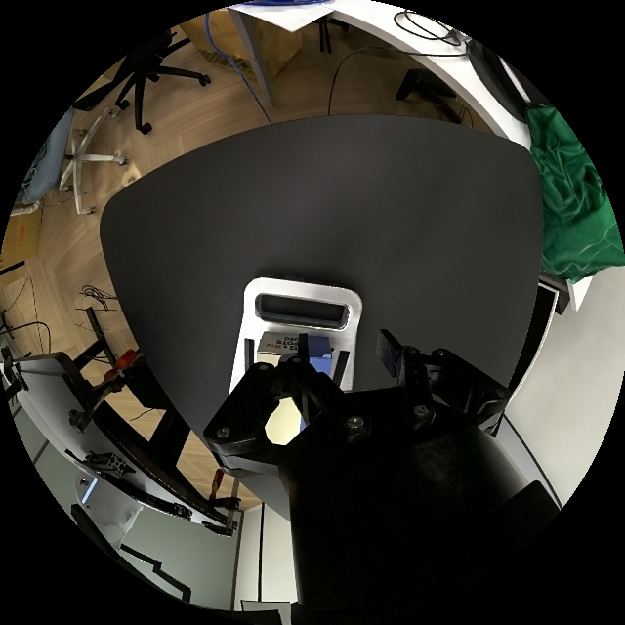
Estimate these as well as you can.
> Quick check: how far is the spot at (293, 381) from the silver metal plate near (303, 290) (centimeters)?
12.0
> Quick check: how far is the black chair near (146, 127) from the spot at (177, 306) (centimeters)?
119.7
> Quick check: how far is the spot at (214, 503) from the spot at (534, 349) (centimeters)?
130.2
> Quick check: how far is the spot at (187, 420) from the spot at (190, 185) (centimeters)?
40.0
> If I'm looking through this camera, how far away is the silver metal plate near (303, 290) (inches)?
8.7
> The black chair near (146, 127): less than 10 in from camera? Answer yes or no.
No
